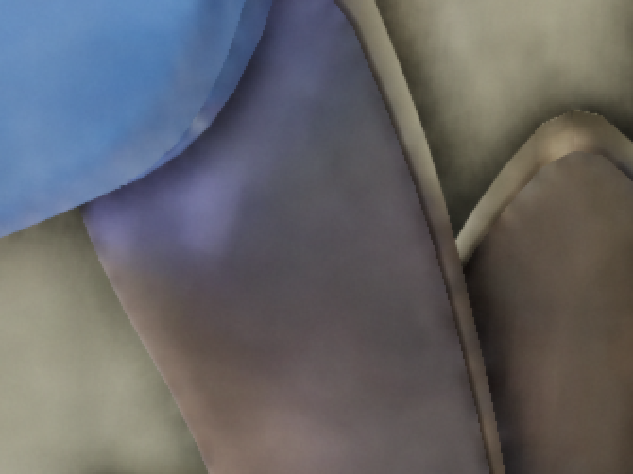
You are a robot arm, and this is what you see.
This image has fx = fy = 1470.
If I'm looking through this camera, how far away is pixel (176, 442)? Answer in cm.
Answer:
Pixel (176, 442) sits about 10.1 centimeters away.
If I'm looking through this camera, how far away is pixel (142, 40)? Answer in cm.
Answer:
Pixel (142, 40) sits about 6.7 centimeters away.
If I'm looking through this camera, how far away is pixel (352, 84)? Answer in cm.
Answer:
Pixel (352, 84) sits about 7.2 centimeters away.
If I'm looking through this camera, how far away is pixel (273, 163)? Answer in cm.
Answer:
Pixel (273, 163) sits about 7.5 centimeters away.
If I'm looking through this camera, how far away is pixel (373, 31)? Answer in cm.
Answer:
Pixel (373, 31) sits about 7.3 centimeters away.
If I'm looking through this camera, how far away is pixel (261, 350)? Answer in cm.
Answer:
Pixel (261, 350) sits about 8.2 centimeters away.
